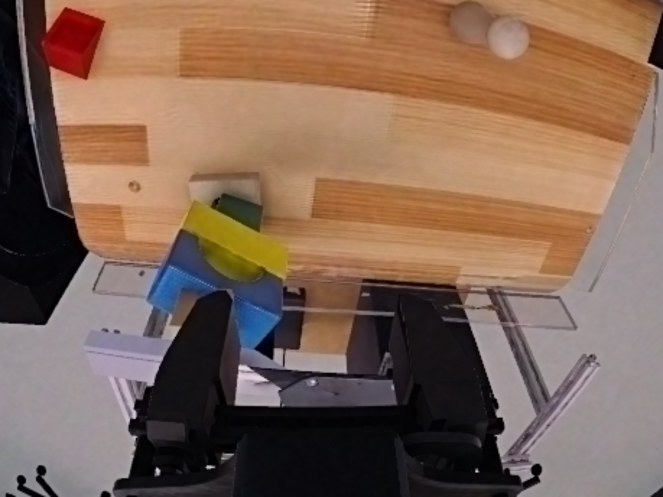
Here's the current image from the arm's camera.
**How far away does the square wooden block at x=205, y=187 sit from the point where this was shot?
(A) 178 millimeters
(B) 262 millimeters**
B

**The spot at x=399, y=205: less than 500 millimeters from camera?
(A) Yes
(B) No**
A

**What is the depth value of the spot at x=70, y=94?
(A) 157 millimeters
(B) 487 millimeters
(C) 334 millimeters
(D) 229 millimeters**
D

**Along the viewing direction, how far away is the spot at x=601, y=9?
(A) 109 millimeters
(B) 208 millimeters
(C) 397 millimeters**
B

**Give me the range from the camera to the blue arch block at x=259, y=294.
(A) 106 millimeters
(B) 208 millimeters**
B

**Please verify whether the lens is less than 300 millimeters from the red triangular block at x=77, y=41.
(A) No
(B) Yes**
B

